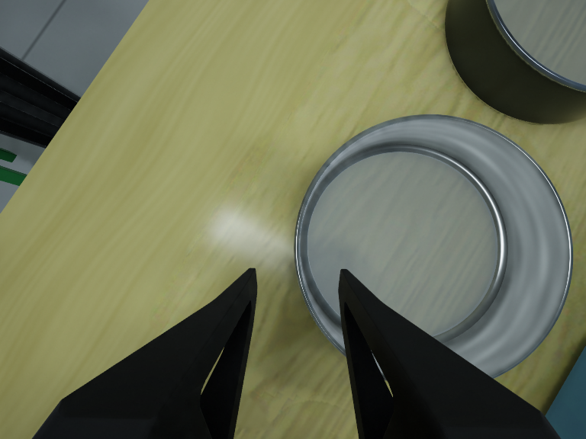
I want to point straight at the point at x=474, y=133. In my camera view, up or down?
up
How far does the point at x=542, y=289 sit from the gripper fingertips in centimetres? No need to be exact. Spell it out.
fourteen centimetres
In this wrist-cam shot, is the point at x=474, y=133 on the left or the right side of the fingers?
right
